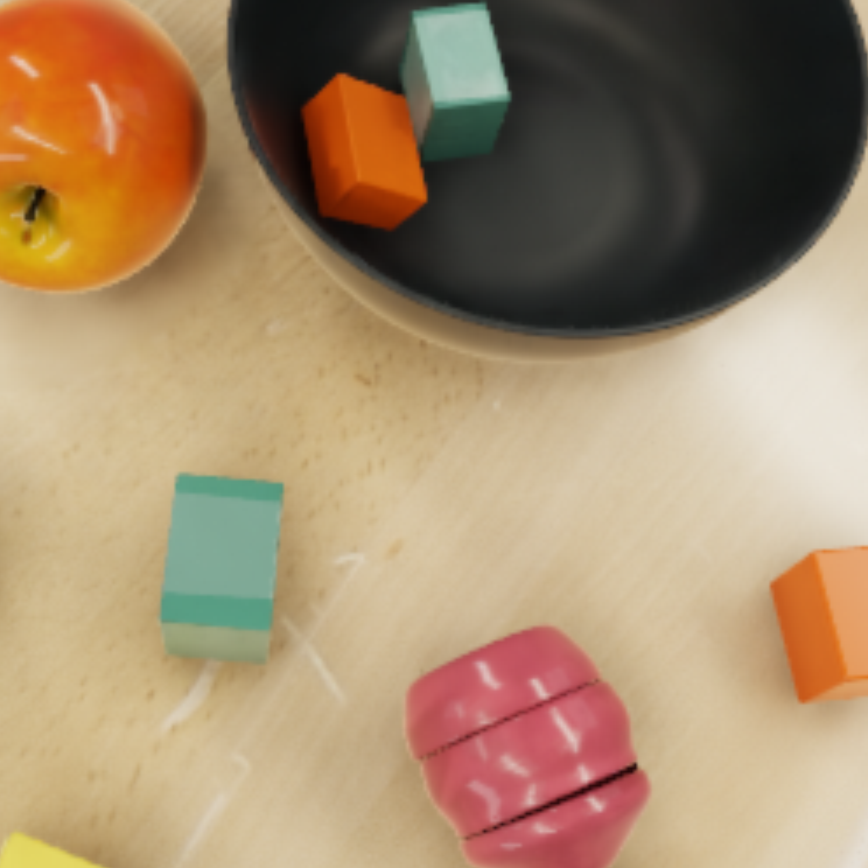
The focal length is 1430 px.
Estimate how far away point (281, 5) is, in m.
0.411
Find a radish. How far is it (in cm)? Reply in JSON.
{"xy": [516, 750], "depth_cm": 31.7}
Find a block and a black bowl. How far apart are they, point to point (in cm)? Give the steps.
Block: at (435, 78), depth ~ 40.7 cm
Black bowl: at (603, 187), depth ~ 43.1 cm
Difference across the image ~ 6.0 cm
Depth difference = 43.1 - 40.7 = 2.4 cm
Distance = sqrt(difference across the image**2 + depth difference**2) = sqrt(6.0**2 + 2.4**2) = 6.5 cm
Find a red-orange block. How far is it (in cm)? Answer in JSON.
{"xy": [841, 607], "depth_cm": 35.1}
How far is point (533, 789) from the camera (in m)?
0.316
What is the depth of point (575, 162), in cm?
43.4
